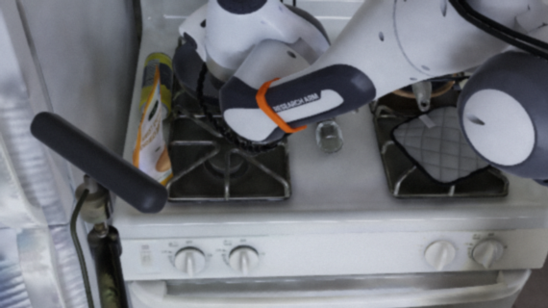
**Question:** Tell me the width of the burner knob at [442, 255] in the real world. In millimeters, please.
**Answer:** Approximately 55 mm.

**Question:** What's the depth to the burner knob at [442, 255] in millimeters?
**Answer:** Approximately 1107 mm.

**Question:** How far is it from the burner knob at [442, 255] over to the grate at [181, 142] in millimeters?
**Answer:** Approximately 493 mm.

